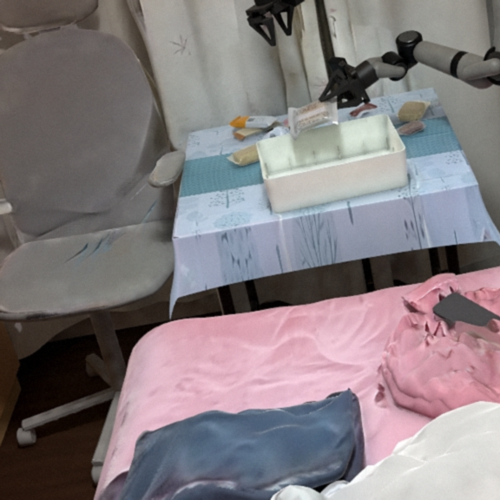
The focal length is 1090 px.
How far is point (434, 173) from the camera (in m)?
2.476
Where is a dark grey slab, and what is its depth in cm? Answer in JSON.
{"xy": [453, 304], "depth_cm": 214.1}
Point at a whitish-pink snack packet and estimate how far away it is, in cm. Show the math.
Position in the image: (301, 122)
Endpoints: (288, 124), (337, 112)
Apparent size = √((337 − 288)² + (124 − 112)²) = 50 px
Physical size ≈ 12.2 cm
Depth = focal length × physical size ÷ apparent size = 1090 × 12.2 ÷ 50 = 266.0 cm
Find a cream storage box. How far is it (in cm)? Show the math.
Position in the image: (345, 147)
Endpoints: (263, 178), (405, 147)
Apparent size = √((405 − 263)² + (178 − 147)²) = 145 px
Physical size ≈ 34.5 cm
Depth = focal length × physical size ÷ apparent size = 1090 × 34.5 ÷ 145 = 259.3 cm
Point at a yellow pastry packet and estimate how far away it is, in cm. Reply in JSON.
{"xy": [248, 155], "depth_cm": 270.1}
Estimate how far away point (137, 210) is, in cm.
302.2
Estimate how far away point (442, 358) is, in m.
1.956
